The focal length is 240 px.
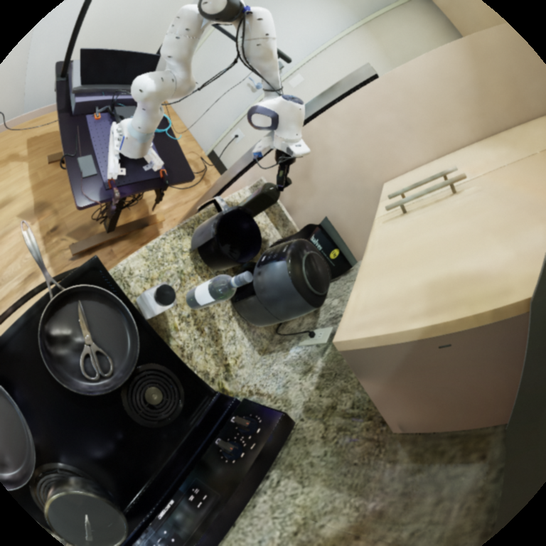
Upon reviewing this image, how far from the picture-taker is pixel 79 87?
1.839 ft

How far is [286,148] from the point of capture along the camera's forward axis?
67.2 cm

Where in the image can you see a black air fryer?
[269, 298]

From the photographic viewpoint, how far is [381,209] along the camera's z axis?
590 millimetres

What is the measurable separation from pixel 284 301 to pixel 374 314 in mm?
474

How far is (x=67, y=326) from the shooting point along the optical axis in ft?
1.404

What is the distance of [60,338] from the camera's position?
0.405 meters

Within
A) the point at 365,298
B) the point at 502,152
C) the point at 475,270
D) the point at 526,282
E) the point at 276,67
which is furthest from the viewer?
the point at 276,67

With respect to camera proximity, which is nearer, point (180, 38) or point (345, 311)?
point (345, 311)

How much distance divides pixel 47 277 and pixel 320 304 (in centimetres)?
78.8

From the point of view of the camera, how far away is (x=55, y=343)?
1.283ft

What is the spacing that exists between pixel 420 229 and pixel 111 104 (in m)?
1.287

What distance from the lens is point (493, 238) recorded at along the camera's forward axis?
0.210 m

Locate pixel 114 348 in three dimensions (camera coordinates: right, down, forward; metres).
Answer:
(-0.417, 0.198, 0.506)

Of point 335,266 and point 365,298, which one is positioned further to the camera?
point 335,266

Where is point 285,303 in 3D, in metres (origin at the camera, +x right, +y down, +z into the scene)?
(0.039, 0.095, 0.740)

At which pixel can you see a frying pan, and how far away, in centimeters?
[116, 339], 51.8 centimeters

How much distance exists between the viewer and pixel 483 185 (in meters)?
0.317

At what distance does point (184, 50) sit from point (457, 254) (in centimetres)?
82.1
